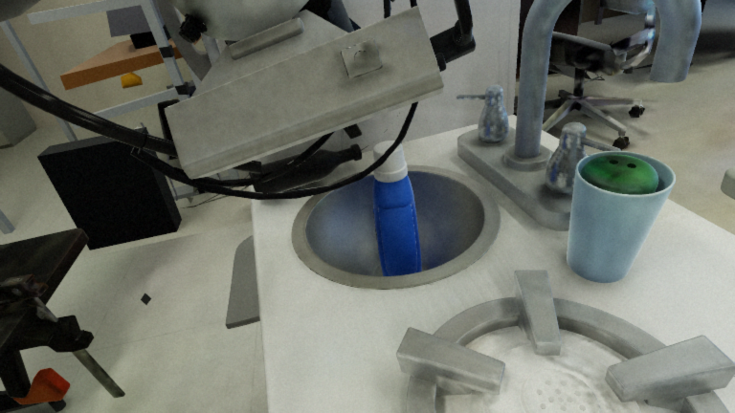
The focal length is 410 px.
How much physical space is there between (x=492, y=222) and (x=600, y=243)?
85 millimetres

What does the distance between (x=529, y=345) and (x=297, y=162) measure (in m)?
0.164

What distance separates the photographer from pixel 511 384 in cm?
18.2

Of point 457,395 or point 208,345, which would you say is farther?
point 208,345

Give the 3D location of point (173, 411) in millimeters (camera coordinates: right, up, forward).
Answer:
(-566, -599, 1199)

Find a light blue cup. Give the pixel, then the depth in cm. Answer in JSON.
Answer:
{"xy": [593, 235], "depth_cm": 22.7}

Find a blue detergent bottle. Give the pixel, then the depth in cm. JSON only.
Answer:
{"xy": [390, 245], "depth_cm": 29.7}

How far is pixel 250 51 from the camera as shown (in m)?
0.202

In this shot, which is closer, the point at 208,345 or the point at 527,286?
the point at 527,286

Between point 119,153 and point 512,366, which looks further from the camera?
point 119,153

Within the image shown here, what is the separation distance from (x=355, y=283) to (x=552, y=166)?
0.527ft

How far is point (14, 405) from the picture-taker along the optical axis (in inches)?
47.33

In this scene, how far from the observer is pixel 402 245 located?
0.969 ft

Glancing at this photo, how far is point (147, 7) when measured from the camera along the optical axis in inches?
69.82

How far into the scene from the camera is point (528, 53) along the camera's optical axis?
28.9 cm

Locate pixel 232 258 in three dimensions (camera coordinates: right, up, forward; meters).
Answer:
(-0.582, -0.224, 1.766)

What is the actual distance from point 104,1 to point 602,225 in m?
2.147

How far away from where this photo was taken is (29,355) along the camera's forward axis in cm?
146.9

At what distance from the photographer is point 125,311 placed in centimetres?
158.7

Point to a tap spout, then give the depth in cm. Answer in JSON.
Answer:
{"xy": [527, 125], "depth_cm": 31.7}

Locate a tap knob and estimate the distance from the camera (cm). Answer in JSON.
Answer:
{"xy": [492, 119], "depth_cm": 36.2}
